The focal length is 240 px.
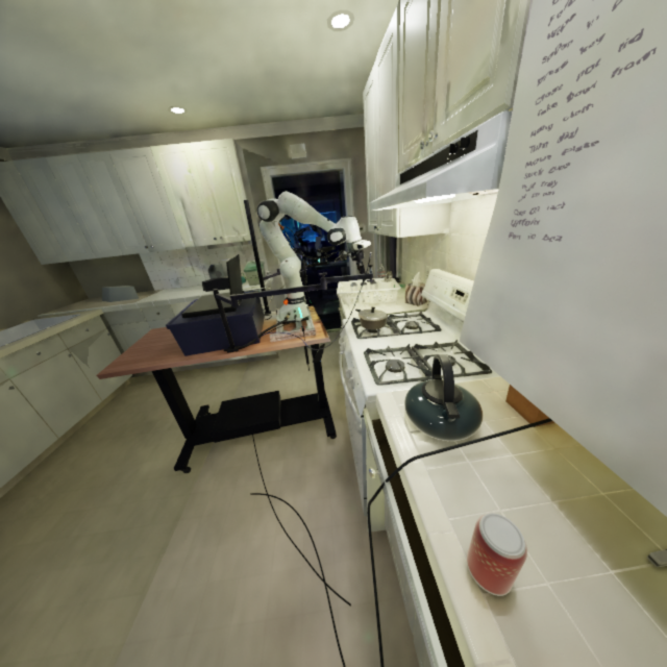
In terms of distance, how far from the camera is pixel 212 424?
6.254 feet

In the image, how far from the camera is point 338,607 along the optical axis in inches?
40.36

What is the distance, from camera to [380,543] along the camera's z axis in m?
1.209

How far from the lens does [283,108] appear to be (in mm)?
2161

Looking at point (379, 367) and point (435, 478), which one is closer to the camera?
point (435, 478)

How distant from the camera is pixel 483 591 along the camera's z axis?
0.394 metres

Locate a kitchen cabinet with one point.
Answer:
(388,129)

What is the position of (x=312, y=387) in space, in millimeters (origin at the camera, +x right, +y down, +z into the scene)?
(-216, 542, 2417)

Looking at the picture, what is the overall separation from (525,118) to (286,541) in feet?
5.979

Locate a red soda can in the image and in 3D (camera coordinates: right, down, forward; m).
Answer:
[505,561], at (0.245, 0.324, 0.340)

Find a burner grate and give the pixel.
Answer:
(395, 317)

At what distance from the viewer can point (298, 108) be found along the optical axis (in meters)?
2.191

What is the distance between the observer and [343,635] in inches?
37.57

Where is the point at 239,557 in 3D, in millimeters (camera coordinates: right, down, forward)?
(-480, 1138, 1218)

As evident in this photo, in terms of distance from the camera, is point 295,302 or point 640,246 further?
point 295,302

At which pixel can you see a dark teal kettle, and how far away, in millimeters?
[440, 425], 617 millimeters

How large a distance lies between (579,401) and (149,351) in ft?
6.078

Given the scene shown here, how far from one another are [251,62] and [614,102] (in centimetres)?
203.3

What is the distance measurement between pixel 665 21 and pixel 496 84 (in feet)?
1.133

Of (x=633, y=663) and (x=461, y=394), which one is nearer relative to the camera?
(x=633, y=663)

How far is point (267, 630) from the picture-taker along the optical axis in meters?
0.987
